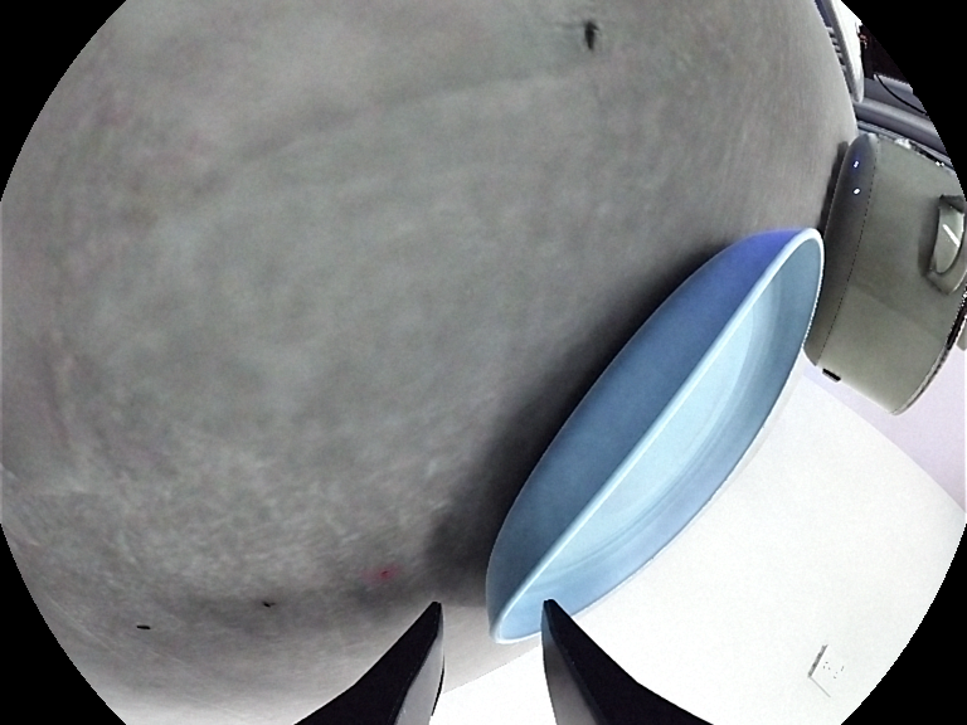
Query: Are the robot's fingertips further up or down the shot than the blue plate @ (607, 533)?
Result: down
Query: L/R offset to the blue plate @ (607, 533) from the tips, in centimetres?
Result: 6.2 centimeters to the right
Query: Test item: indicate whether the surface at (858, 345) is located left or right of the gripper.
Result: right
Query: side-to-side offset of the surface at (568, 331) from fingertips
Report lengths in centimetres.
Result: 1.5 centimeters to the right
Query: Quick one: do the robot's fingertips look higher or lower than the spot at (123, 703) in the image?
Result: higher
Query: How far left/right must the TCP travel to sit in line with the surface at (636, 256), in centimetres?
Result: 3.1 centimeters to the right
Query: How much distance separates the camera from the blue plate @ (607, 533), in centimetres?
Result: ~16.1 centimeters
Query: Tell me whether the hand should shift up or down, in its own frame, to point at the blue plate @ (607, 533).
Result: down
